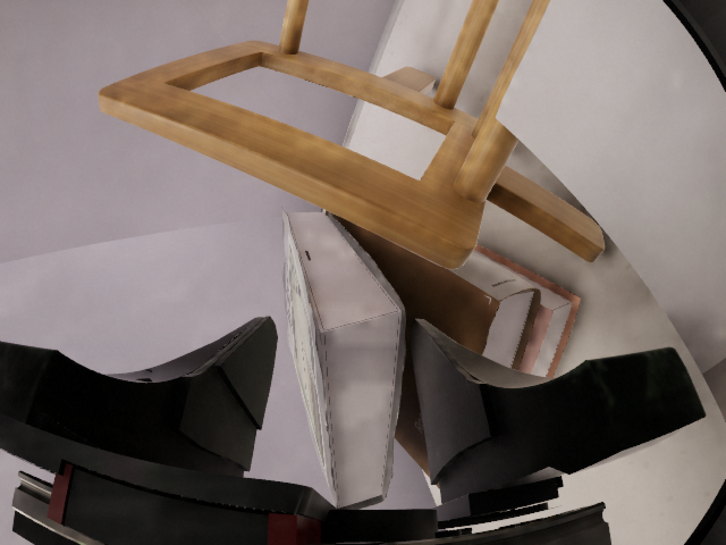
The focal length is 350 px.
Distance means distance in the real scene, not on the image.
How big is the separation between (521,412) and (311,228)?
23.6 centimetres

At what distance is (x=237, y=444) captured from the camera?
0.104 meters

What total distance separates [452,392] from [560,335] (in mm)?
138

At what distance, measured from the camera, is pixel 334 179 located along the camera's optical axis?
4.70 inches

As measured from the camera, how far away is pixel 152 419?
6.1 cm

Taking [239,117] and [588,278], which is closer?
[239,117]

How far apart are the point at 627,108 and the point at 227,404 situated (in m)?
0.133

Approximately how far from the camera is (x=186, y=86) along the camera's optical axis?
16.4cm

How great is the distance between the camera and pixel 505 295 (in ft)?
0.496

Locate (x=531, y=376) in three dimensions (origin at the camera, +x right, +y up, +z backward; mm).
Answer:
(40, -25, -75)

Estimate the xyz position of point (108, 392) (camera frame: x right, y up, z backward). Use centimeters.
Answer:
(-4.5, -2.1, -4.8)

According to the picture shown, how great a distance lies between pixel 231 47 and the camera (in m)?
0.205

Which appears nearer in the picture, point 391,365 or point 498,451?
point 498,451

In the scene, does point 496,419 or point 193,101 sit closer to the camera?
point 496,419

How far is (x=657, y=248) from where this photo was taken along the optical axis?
55 millimetres

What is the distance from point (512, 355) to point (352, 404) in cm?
9.3

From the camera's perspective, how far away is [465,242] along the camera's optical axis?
11.5 cm
